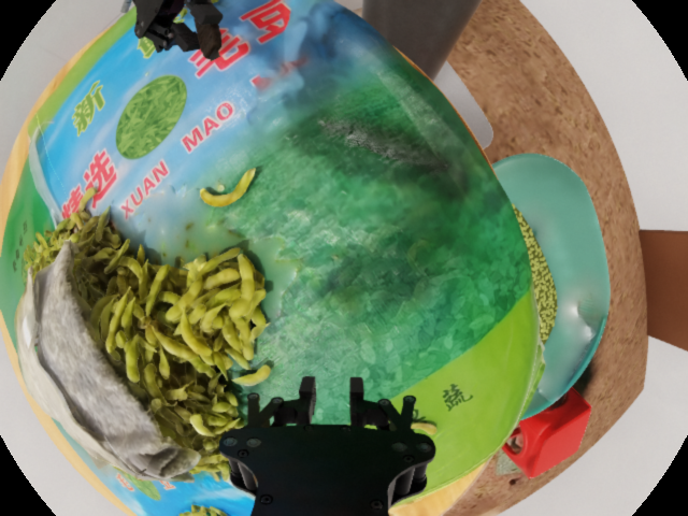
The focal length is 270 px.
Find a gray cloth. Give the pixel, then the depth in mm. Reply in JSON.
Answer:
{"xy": [120, 416], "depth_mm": 142}

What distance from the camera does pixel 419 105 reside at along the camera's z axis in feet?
0.705

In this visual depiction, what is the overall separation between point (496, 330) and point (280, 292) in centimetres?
21.5

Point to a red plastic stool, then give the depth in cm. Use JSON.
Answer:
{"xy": [567, 427], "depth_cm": 55.6}

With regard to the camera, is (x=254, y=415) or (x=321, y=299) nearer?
(x=254, y=415)

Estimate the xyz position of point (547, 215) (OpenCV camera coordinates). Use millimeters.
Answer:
(403, -84, 415)

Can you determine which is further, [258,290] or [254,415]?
[258,290]

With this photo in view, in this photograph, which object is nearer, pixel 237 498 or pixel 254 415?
pixel 254 415

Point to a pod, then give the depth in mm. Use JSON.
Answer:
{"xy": [211, 200], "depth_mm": 217}

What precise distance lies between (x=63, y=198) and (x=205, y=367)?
323 millimetres

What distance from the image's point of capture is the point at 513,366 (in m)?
0.243

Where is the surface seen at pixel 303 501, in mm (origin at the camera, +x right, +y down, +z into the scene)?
(-13, 79, 60)

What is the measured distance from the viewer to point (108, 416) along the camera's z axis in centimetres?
13.9

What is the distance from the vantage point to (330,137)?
218 mm

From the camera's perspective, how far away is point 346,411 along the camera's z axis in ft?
0.792

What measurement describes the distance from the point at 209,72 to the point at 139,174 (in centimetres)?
13.4

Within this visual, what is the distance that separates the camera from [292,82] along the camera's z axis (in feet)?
0.690

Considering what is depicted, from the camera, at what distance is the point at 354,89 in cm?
21.5

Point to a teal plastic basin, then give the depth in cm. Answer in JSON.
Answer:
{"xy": [547, 181], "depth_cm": 35.5}

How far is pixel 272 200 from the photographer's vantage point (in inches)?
8.91

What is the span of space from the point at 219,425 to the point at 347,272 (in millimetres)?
205
